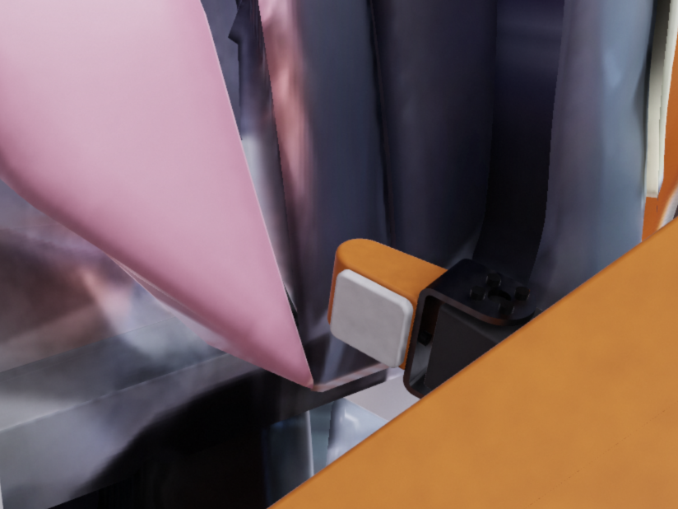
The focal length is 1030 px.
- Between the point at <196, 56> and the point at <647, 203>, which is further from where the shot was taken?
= point at <647, 203>
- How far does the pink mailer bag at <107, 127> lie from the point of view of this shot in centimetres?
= 24.7
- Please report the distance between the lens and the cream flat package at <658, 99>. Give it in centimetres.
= 31.8
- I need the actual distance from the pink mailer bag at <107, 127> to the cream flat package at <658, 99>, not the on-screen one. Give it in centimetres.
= 16.9
